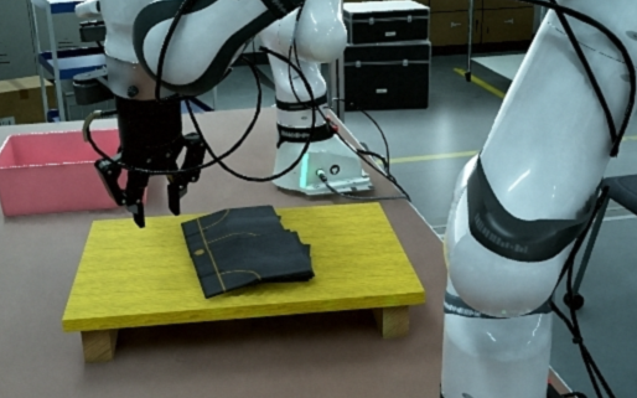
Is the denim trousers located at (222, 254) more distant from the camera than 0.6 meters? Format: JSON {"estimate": true}
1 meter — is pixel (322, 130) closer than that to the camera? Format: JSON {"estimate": false}
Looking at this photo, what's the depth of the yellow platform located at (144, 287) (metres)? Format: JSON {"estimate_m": 1.29}
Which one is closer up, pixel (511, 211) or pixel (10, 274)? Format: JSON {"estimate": "pixel (511, 211)"}
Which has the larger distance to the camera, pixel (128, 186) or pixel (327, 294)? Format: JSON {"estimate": "pixel (327, 294)"}
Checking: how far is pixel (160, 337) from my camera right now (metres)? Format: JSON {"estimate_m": 1.31}
